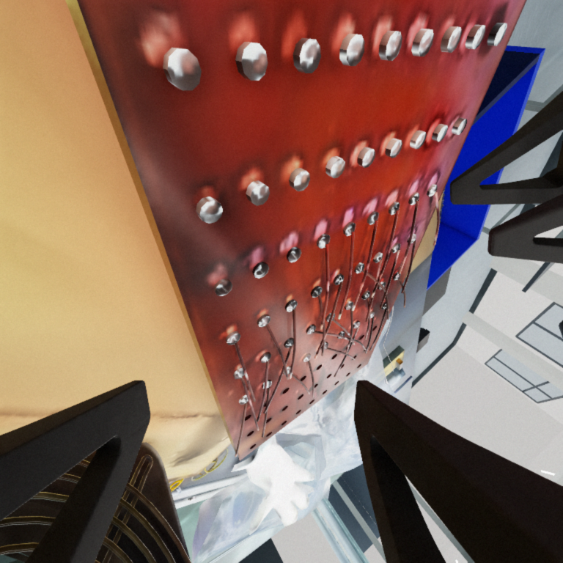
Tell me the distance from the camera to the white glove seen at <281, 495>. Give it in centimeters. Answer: ~40.2 centimetres
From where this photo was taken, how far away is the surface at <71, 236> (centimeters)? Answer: ~9.4 centimetres
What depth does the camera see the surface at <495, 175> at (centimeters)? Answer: ~73.2 centimetres
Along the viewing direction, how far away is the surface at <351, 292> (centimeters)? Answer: ~15.7 centimetres
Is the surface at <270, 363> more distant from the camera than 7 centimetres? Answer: yes
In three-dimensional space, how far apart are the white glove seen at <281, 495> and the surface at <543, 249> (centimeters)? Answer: ~44.6 centimetres
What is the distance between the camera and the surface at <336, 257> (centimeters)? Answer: ~12.5 centimetres
